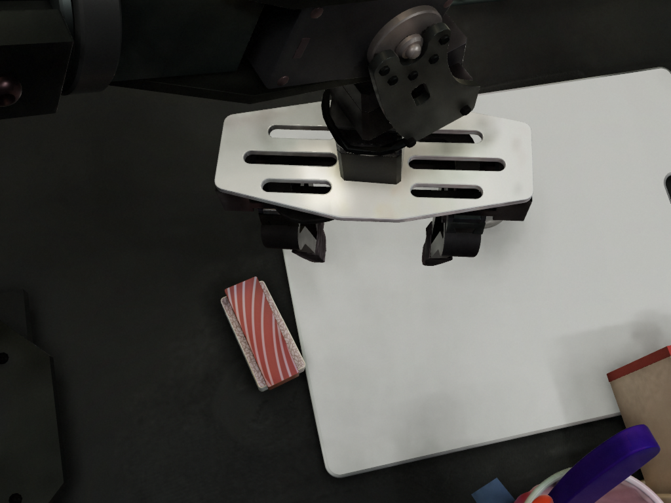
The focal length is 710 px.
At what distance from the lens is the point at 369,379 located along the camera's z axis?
0.512 m

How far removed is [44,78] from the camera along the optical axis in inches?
6.26

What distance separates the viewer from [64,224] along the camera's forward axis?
53.5cm

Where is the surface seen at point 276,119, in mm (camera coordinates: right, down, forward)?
(-29, -65, 349)

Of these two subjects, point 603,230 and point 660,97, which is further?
point 660,97

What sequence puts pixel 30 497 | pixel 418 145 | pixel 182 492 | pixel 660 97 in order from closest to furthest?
pixel 418 145, pixel 30 497, pixel 182 492, pixel 660 97

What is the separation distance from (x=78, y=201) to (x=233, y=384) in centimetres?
18.5

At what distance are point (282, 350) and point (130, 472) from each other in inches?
5.26

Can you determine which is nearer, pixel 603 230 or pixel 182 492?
pixel 182 492

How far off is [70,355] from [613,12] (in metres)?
0.541

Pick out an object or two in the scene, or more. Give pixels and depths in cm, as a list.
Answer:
- blue utensil (633, 448): 35.6 cm
- toy salmon sushi (245, 310): 49.2 cm

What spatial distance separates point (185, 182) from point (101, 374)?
0.158m

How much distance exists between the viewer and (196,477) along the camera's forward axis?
1.598ft

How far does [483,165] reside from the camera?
0.350 meters

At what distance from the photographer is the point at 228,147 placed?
0.344 m

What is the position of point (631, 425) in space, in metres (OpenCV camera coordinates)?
(0.211, 0.124, 0.506)

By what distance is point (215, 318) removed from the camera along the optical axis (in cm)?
52.2

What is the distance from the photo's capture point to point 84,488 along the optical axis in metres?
0.479
